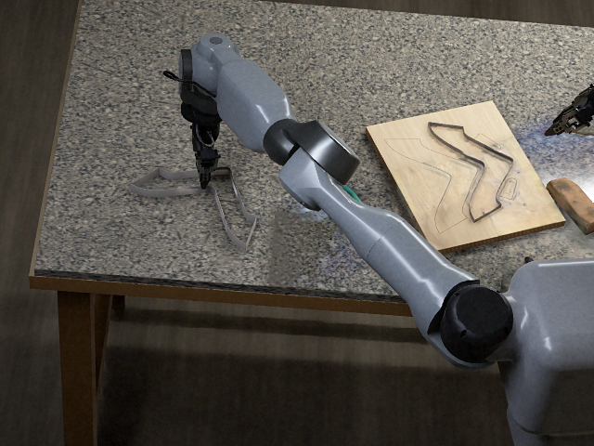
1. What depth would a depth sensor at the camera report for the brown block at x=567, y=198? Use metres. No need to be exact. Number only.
3.1
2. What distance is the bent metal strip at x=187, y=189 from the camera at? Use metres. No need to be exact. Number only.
3.0
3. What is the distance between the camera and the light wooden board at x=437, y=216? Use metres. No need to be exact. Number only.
3.0
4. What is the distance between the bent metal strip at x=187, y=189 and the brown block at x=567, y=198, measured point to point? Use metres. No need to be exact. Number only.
0.7
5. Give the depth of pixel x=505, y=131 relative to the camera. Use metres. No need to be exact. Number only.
3.2
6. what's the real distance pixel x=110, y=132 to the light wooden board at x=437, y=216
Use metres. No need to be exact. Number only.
0.6
